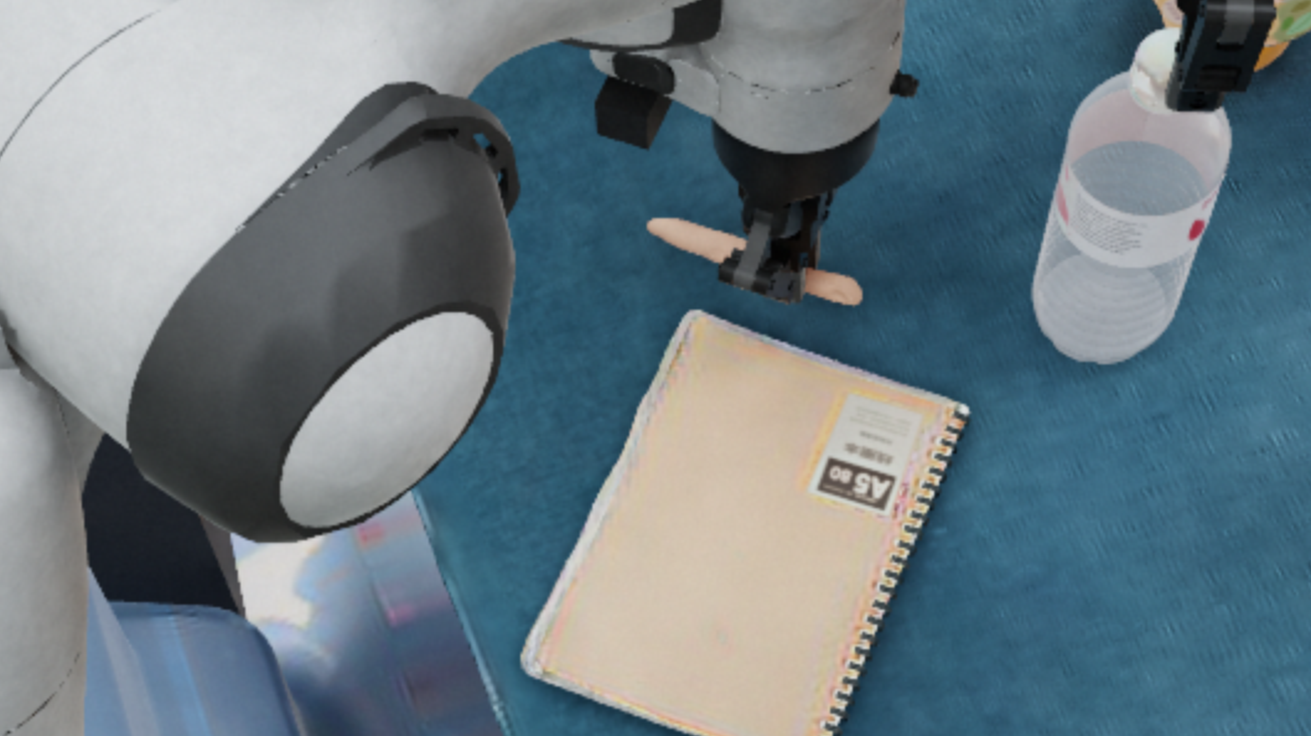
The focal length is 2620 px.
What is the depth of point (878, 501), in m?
1.279
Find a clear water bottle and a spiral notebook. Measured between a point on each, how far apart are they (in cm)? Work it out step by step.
Clear water bottle: at (1121, 182), depth ≈ 114.5 cm
Spiral notebook: at (672, 593), depth ≈ 127.7 cm
Gap in the image plane ≈ 25.1 cm
Depth gap = 127.7 - 114.5 = 13.2 cm
Straight-line distance = √(gap in the image plane² + depth gap²) = √(25.1² + 13.2²) = 28.4 cm
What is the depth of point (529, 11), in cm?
65.0
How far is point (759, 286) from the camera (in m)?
1.209
